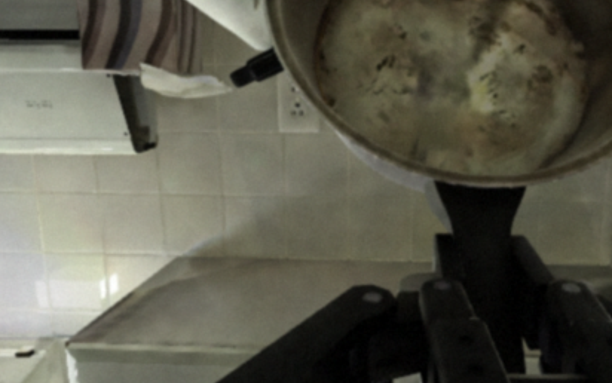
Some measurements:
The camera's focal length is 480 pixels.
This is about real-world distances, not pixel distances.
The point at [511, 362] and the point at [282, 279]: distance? 0.657 meters
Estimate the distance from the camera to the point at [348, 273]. 0.788 meters
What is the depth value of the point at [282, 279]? 0.781 meters
